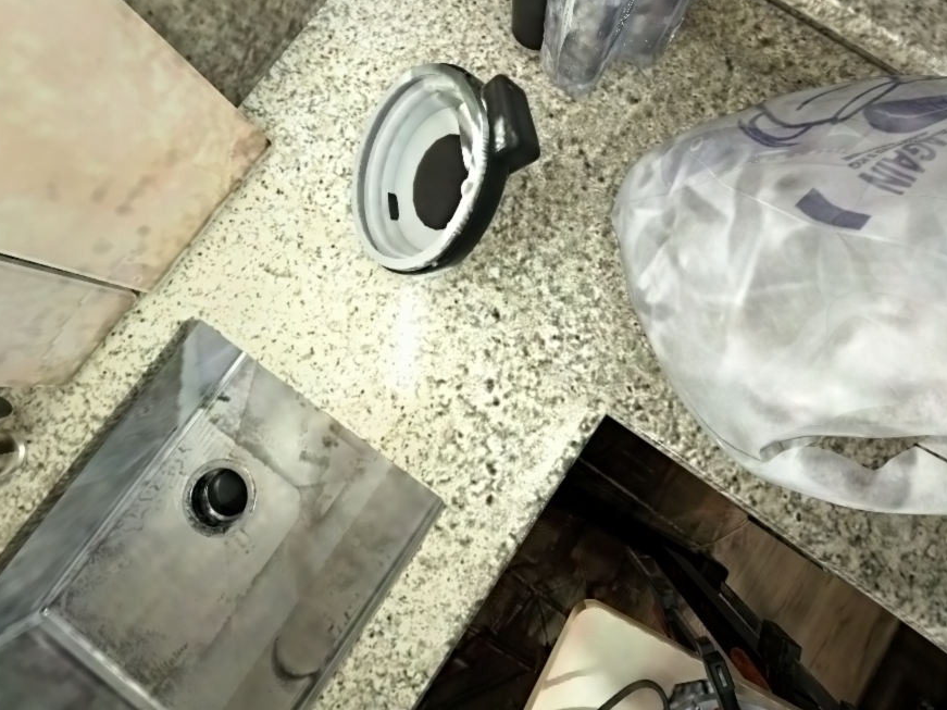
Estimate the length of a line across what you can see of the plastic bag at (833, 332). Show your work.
Actual size ≈ 34.7 cm
Endpoints: (833, 83), (833, 503)
Size in the image = 503 - 83 = 420 px
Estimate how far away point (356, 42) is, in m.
0.53
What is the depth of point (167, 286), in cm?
49.0
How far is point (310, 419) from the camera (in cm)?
61.7
